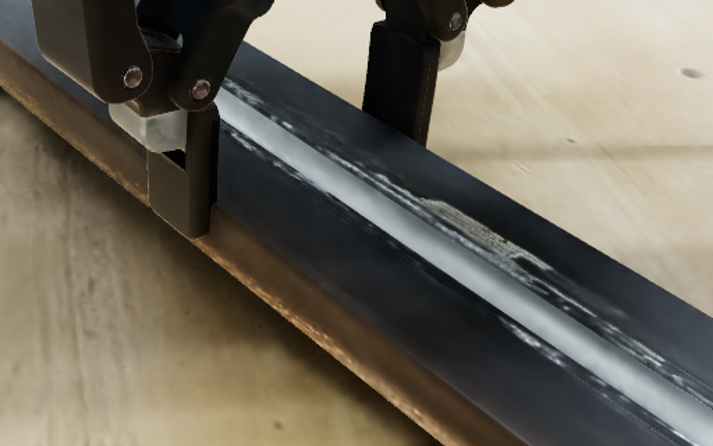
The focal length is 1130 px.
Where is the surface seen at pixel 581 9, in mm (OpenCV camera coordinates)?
(98, -93, 490)

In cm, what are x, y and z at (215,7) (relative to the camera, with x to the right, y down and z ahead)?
(-3.1, -4.7, 24.7)

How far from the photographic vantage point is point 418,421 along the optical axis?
23.7cm

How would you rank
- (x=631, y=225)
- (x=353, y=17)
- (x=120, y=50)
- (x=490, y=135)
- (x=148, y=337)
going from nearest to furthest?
(x=120, y=50), (x=148, y=337), (x=631, y=225), (x=490, y=135), (x=353, y=17)

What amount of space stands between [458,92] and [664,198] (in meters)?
0.088

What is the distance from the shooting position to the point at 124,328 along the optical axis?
0.887 ft

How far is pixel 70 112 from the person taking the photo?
0.319 m

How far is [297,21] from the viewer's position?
0.445 metres

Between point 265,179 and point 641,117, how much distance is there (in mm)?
172

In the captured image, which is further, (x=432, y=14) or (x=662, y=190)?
(x=662, y=190)

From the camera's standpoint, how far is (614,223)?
336 millimetres

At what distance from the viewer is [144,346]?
0.871 feet

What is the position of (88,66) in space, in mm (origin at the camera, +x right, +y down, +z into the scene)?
(-56, -33, 234)

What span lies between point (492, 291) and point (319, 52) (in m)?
0.178

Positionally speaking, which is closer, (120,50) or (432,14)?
(120,50)

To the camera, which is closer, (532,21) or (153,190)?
(153,190)

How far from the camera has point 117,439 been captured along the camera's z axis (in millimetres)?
238

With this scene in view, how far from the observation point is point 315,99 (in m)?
0.330

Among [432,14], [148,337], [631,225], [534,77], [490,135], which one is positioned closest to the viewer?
[148,337]

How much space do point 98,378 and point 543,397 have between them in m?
0.100

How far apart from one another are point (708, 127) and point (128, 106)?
228 mm

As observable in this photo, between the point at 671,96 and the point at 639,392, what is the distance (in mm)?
203

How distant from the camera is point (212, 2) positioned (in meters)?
0.247
